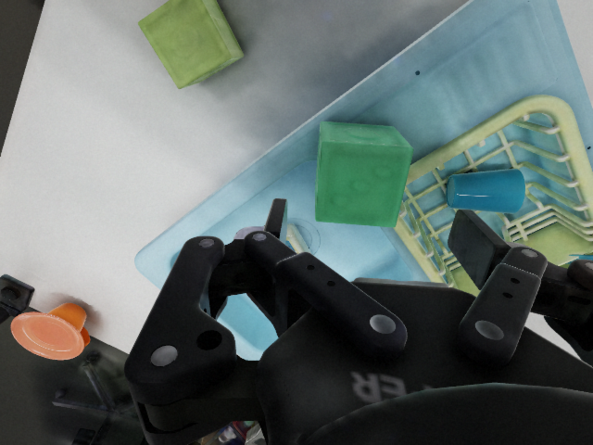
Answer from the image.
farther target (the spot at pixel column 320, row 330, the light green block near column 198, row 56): The light green block near column 198, row 56
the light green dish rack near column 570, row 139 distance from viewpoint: 21.9 cm
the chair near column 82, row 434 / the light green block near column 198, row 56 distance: 182.6 cm
